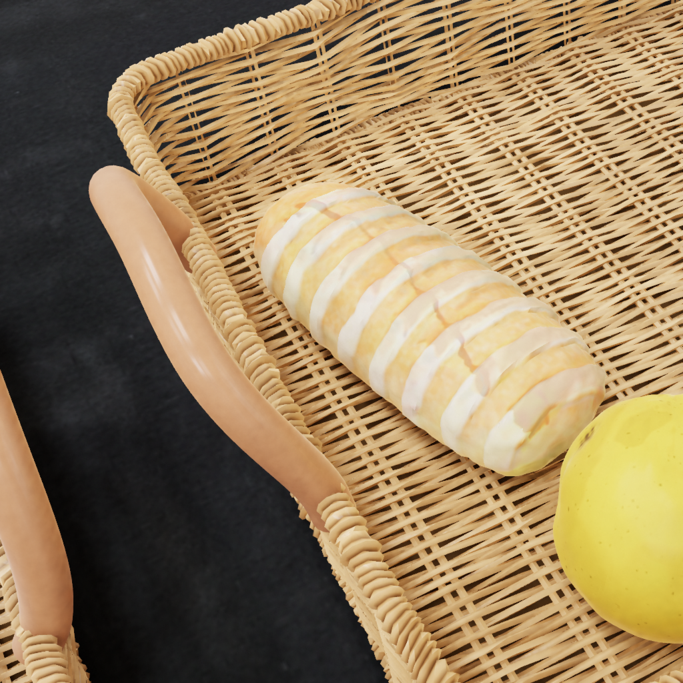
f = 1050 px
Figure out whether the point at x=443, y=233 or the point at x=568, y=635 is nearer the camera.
In the comparison between the point at x=568, y=635 and the point at x=443, y=233, the closer to the camera is the point at x=568, y=635.
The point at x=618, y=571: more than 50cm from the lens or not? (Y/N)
N
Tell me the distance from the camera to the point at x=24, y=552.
The image puts the point at x=24, y=552 at a depth of 23.0cm.
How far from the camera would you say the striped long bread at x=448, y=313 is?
The striped long bread at x=448, y=313 is at a depth of 32.0cm.
